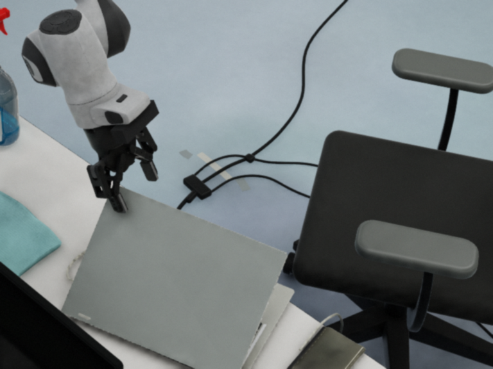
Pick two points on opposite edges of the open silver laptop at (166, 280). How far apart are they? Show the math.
True span ≈ 33.9 cm
Edges: (86, 247), (275, 325)
Span in the image = sqrt((275 - 86)^2 + (325 - 247)^2) = 204 px
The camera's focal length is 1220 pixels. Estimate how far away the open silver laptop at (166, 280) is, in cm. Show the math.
Distance = focal length * true span / span in the image = 1220 * 33.9 / 204 = 202.7 cm
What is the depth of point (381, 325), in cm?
288.3
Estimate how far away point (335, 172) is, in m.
2.749
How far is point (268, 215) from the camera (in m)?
3.333
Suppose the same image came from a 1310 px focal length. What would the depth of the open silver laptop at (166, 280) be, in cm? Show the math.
Distance = focal length * true span / span in the image = 1310 * 33.9 / 204 = 217.7 cm
